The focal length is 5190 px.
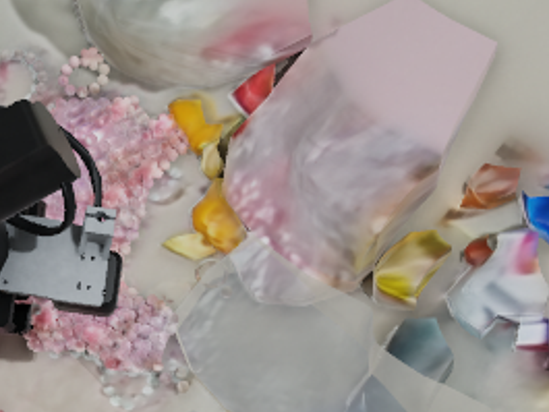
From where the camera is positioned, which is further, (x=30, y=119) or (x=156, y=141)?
(x=156, y=141)

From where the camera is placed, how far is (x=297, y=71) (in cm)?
359.9

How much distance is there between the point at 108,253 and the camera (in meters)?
3.368

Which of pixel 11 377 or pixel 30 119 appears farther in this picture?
pixel 11 377

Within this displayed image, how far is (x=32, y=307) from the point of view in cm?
347.4

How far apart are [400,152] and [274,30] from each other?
138 millimetres

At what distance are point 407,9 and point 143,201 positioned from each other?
0.234m

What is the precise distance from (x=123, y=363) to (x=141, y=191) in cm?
12.9

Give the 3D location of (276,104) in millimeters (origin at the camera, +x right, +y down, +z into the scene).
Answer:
(1, -70, 3581)

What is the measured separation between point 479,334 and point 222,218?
7.65 inches

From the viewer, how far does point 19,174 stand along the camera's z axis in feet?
10.779

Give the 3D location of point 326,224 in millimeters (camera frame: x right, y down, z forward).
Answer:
(35, 13, 3536)

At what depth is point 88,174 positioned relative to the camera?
356.6cm

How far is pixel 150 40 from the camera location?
3.589 metres

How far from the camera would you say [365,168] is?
3.542 metres

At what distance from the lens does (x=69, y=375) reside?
3.529 metres

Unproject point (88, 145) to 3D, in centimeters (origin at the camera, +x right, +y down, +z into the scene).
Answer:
(-12.8, -4.1, 358.0)

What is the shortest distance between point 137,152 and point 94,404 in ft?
0.623

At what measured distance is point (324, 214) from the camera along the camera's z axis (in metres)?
3.533

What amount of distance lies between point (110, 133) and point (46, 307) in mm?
140
